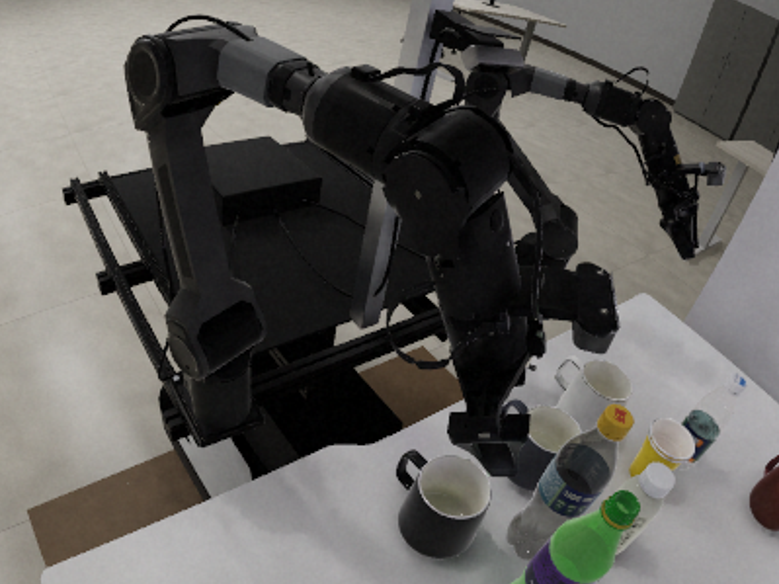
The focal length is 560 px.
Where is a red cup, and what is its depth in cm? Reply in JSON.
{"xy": [778, 485], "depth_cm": 67.9}
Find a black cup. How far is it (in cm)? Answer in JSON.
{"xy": [451, 483], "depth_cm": 64.0}
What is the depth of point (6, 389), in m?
1.390
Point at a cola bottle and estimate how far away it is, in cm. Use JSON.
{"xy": [592, 458], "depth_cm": 49.1}
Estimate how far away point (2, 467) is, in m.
1.208
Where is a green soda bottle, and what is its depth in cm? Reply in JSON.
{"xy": [571, 571], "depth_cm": 43.3}
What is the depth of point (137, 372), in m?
1.572
